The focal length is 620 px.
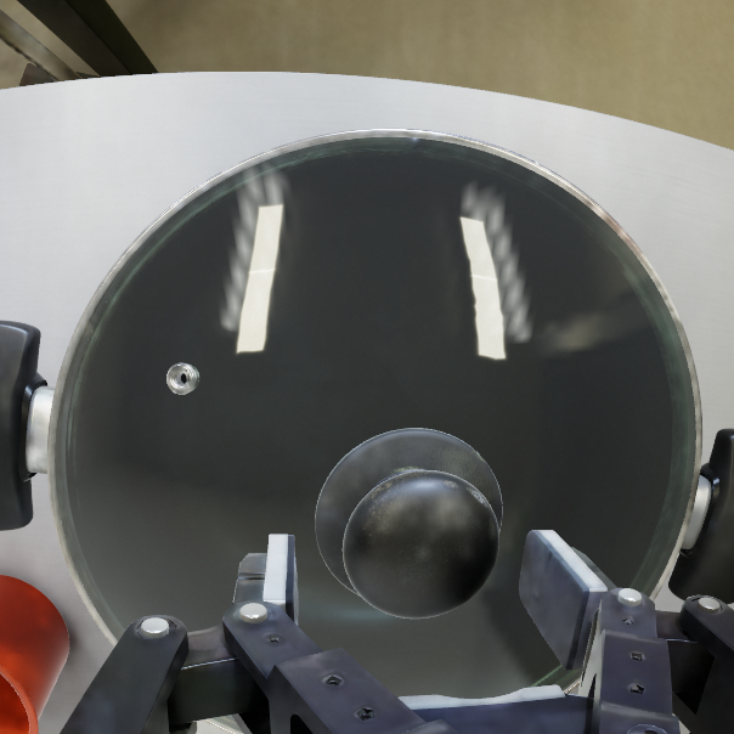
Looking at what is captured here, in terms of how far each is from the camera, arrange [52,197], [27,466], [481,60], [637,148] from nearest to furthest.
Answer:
[27,466]
[52,197]
[637,148]
[481,60]

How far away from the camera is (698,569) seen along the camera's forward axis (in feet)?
0.772

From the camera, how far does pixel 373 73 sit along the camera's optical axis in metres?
1.153

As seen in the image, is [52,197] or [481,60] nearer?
[52,197]

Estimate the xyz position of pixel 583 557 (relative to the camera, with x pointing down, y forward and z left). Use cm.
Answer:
(4.7, 14.8, -5.7)

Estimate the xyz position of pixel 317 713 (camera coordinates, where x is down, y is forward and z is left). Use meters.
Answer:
(0.047, 0.074, 0.006)

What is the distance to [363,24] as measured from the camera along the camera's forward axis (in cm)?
113.4

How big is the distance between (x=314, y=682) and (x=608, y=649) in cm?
5.0

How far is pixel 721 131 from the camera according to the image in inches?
49.21

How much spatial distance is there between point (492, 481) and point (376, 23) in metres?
1.204

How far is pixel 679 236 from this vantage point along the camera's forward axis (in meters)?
0.319

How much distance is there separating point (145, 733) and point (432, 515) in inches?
3.90

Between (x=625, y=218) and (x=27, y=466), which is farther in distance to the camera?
(x=625, y=218)

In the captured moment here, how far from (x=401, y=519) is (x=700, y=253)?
0.270 meters

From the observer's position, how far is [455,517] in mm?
160

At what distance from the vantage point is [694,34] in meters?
1.207

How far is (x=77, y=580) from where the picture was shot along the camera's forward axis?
0.197 metres
